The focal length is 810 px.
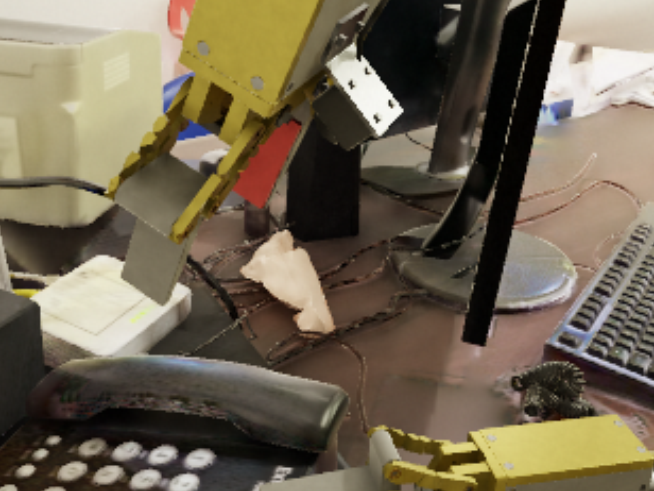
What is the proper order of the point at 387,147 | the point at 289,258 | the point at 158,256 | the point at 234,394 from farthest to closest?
the point at 387,147
the point at 289,258
the point at 234,394
the point at 158,256

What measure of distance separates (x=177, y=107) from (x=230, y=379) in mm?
234

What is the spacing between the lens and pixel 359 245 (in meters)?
1.06

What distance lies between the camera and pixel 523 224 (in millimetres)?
1153

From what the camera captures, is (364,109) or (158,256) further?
(158,256)

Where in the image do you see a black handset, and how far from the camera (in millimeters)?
[302, 409], 473 millimeters

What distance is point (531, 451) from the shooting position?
448mm

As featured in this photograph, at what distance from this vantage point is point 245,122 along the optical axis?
29.2cm

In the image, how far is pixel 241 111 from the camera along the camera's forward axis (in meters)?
0.29

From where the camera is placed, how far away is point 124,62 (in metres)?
0.84

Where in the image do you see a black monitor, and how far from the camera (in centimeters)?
[525, 281], 96.3 centimeters

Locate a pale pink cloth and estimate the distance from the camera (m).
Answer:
[294,264], 0.947 m

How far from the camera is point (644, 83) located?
1.94 m

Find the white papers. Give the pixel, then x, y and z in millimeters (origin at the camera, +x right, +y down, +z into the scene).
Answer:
(644,96), at (721, -338, 1827)

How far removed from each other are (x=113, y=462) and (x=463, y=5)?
88.9 centimetres

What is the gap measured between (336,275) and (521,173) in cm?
38.8

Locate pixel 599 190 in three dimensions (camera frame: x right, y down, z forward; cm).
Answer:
(43.5, -8.9, 129.1)

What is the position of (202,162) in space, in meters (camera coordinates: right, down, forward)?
(-0.190, -0.127, 1.236)

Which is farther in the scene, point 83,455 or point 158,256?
point 83,455

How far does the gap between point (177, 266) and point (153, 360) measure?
205mm

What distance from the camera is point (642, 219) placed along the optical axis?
111.7cm
